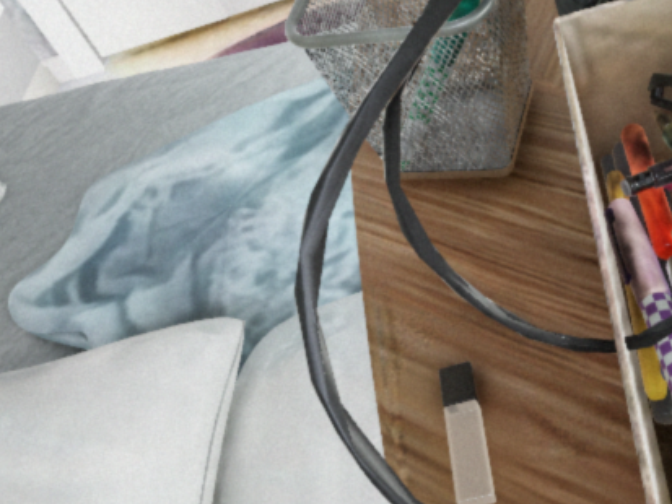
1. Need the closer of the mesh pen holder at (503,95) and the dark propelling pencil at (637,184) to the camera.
the dark propelling pencil
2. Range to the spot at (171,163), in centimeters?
about 135.2 centimeters
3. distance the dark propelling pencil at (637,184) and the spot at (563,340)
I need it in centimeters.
about 10.1 centimeters
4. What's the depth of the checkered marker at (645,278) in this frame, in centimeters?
about 34.5 centimeters
